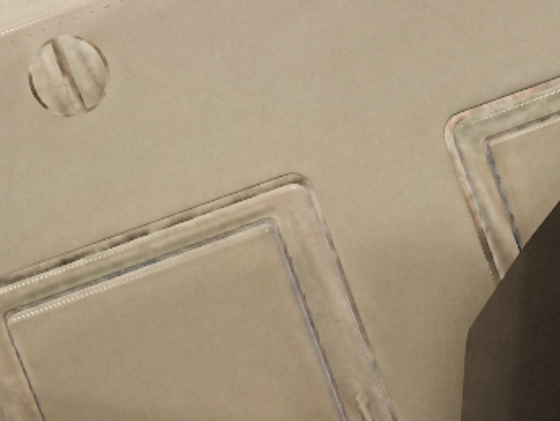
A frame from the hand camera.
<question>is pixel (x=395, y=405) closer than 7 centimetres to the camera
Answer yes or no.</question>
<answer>No</answer>
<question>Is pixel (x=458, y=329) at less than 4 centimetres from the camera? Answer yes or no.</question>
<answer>No</answer>
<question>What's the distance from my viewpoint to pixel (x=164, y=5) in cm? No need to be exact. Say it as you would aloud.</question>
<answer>Eight centimetres</answer>
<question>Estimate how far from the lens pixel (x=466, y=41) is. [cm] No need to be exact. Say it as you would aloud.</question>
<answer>Eight centimetres</answer>
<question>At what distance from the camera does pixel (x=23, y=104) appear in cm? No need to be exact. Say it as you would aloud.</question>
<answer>Eight centimetres</answer>
